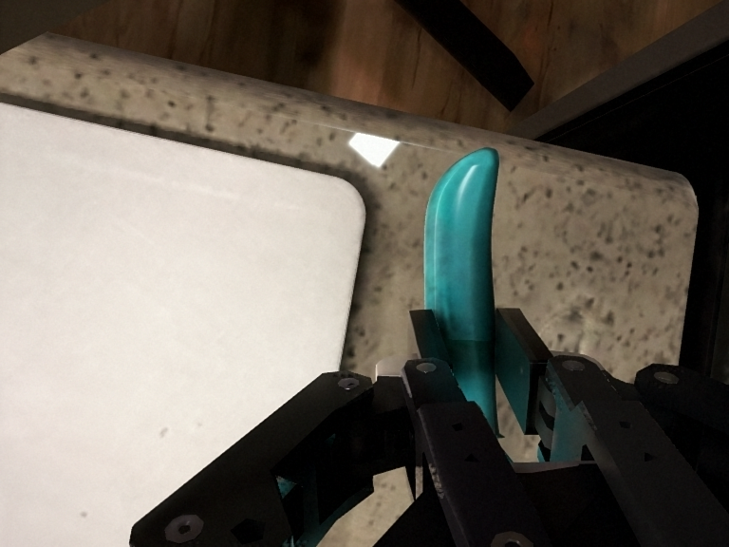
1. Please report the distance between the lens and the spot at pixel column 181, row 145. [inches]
7.7 in or so.
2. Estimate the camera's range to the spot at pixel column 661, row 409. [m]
The camera is 0.117 m from the spot at pixel column 661, row 409.
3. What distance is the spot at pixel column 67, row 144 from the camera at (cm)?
Approximately 18.7 cm.
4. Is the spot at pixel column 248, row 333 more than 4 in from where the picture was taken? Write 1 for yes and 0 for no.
1
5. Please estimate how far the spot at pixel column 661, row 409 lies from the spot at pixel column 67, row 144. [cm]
They're about 19.7 cm apart.
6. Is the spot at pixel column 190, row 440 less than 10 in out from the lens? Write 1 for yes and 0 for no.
1
